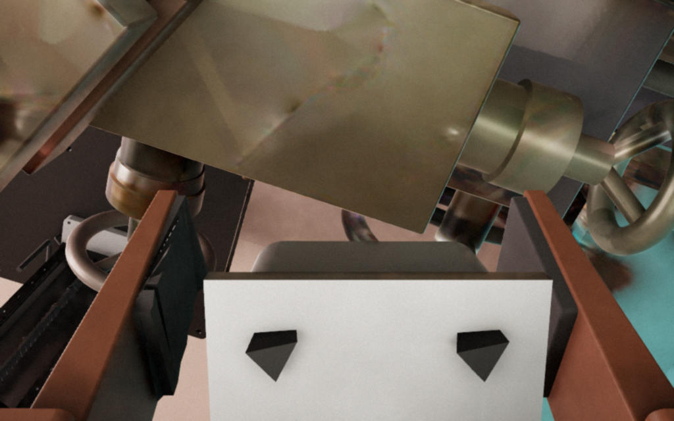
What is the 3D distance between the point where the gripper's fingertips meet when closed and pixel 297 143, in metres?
0.158

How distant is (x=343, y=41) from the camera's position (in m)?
0.263

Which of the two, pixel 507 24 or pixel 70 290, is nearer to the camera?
pixel 507 24

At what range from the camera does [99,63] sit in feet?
0.616

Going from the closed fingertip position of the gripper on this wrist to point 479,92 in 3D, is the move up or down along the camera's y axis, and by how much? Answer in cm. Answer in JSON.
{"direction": "up", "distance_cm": 6.2}

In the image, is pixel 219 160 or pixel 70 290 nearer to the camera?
pixel 219 160

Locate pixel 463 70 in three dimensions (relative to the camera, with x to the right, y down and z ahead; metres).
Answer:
(0.058, -0.064, 0.264)

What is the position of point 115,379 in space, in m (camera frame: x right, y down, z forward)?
(-0.036, 0.027, 0.093)

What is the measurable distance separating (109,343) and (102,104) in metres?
0.210

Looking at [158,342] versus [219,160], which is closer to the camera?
[158,342]

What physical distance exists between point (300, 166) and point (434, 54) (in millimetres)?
85

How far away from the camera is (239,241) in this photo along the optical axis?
1.564 m

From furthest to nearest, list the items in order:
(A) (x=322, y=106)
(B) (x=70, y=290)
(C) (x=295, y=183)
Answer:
1. (B) (x=70, y=290)
2. (C) (x=295, y=183)
3. (A) (x=322, y=106)

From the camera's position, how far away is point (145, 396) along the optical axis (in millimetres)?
108

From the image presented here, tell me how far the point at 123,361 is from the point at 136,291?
1.3 centimetres

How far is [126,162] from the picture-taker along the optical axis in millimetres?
465

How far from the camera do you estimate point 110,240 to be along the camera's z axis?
1.113 m

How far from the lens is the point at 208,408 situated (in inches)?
73.57

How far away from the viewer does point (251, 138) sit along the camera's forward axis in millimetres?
289

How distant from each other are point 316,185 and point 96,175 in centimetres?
88.6

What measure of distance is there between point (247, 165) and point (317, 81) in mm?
58

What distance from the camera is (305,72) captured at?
0.271 metres

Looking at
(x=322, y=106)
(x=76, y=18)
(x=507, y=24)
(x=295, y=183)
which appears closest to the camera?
(x=76, y=18)

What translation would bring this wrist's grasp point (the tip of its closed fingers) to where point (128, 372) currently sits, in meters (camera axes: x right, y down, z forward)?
(-0.039, 0.021, -0.037)

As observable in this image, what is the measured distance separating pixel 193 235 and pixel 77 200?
1.067m

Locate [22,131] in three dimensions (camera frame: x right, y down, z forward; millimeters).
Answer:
(-109, -28, 200)

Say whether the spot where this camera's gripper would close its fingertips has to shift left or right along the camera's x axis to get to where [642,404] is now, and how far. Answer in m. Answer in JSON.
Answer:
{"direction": "right", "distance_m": 0.041}
